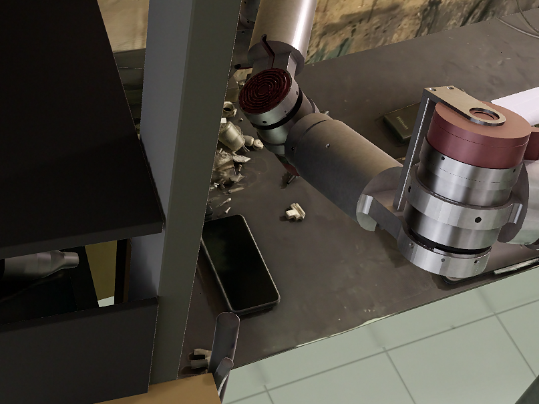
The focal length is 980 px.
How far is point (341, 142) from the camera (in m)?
1.111
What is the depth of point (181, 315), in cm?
113.4
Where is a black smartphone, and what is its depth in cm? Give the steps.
Position in the image: (242, 286)
Edge pixels: (213, 275), (261, 254)
Apparent size = sqrt((261 - 213)**2 + (275 - 254)**2) = 52 px
Physical size ~ 8.1 cm
Depth = focal length * physical size / apparent size = 980 * 8.1 / 52 = 152.7 cm
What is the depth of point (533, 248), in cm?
99.7
